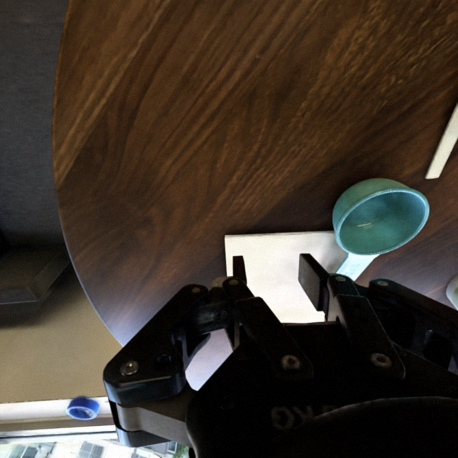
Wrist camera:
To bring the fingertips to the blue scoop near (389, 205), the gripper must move 10.2 centimeters right, 3.7 centimeters up and 3.6 centimeters forward.
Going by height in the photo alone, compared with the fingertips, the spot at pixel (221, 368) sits lower.
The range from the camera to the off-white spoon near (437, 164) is 18.2 centimeters.
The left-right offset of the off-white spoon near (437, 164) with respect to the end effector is 12.7 centimeters right.
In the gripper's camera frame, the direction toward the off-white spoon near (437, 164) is up.
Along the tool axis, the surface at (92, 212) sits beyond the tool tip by 4.8 centimeters.
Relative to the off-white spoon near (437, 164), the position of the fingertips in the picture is lower.
